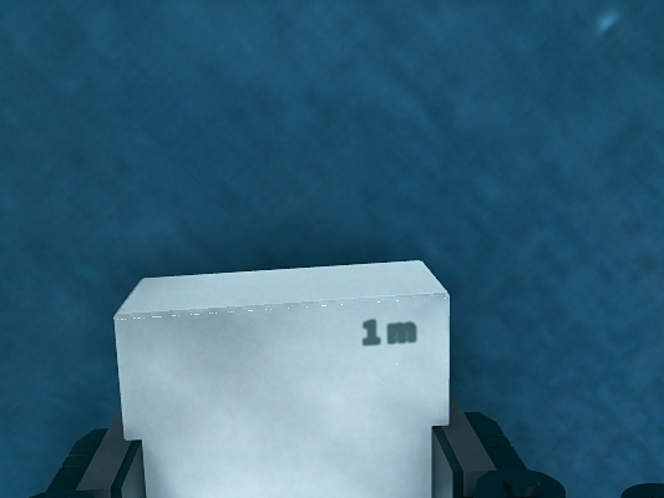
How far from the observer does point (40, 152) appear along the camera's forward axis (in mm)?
168

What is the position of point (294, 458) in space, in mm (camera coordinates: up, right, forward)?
(-35, -6, 132)

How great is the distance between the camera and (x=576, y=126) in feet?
0.570

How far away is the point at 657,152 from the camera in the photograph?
17.6 centimetres

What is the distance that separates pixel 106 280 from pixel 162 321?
0.181ft

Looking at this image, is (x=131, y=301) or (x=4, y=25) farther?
(x=4, y=25)

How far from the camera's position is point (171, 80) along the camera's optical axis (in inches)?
6.54

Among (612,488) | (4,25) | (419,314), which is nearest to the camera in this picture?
(419,314)

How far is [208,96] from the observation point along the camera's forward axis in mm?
167

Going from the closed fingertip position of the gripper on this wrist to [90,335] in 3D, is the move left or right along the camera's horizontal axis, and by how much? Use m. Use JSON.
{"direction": "left", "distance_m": 0.047}

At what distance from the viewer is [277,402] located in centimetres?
13.0

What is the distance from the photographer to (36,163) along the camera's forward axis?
0.168m

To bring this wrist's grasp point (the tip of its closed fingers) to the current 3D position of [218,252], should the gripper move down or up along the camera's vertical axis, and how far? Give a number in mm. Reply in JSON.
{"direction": "up", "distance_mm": 38}

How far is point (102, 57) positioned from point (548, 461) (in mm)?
140

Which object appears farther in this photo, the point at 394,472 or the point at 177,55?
the point at 177,55

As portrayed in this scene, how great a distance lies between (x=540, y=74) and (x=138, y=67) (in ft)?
0.282

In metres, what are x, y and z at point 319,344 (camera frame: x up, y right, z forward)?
(-0.016, -0.002, 0.128)

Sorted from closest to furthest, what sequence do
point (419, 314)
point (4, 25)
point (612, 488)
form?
point (419, 314), point (4, 25), point (612, 488)

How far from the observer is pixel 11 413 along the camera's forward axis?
0.596 ft

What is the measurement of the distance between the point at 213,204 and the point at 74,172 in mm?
31

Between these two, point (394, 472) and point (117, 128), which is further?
point (117, 128)

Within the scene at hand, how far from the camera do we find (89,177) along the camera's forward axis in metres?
0.170

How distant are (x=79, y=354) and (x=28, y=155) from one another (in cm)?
4.7

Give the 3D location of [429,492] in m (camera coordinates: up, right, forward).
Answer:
(-0.042, 0.017, 0.135)

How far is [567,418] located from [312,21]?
4.36 inches

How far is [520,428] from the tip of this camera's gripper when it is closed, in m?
0.068

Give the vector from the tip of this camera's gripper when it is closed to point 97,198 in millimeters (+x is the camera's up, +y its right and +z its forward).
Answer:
(50, -43, 22)
